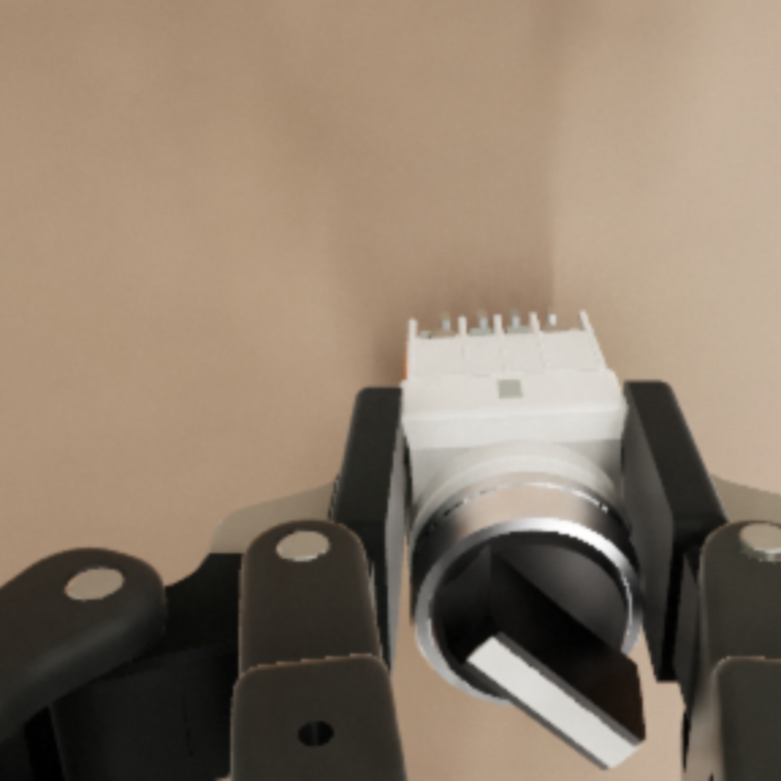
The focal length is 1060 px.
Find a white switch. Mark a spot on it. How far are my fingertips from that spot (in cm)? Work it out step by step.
Where the fingertips would meet: pixel (511, 447), depth ≈ 14.8 cm
White switch: pixel (519, 600), depth ≈ 11.7 cm
Ahead = object depth - fingertip depth = 11.7 - 14.8 = -3.1 cm
Right of the fingertips ≈ -0.1 cm
Down from the fingertips ≈ 1.5 cm
Distance = sqrt(ahead^2 + right^2 + down^2) = sqrt((-3.1)^2 + (-0.1)^2 + 1.5^2) = 3.4 cm
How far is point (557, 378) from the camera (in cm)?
14.7
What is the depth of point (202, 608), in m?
0.102
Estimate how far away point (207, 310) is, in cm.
19.2
